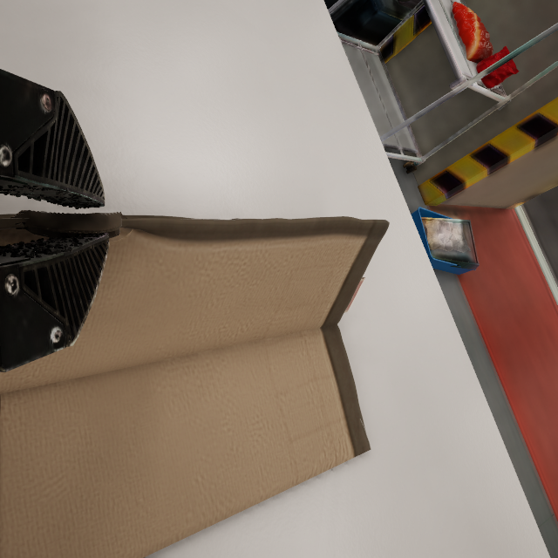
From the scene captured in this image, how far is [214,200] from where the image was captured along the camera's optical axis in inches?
14.16

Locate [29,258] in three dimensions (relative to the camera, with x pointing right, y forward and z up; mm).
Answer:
(-65, 143, 5)

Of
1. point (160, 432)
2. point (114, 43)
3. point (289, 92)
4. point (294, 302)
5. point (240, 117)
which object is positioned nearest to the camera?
point (160, 432)

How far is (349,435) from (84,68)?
0.916ft

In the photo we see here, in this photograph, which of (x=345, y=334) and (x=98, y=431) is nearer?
(x=98, y=431)

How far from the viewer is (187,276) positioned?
0.825 ft

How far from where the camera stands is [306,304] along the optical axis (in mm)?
332

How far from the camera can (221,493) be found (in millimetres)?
276

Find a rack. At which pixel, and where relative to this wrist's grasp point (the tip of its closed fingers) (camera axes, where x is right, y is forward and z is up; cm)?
(441,15), offset (59.8, 159.4, 83.7)

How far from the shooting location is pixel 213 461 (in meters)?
0.278

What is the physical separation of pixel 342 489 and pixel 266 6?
40.3 centimetres

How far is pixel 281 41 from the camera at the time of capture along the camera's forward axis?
0.482 m

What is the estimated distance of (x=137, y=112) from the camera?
1.141 ft

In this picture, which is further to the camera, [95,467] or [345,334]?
[345,334]

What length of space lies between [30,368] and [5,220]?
7.2cm

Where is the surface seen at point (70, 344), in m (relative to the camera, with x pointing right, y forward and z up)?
(-0.061, 0.162, -0.019)

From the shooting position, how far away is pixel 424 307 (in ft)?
1.520

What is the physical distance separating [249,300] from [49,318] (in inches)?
5.93
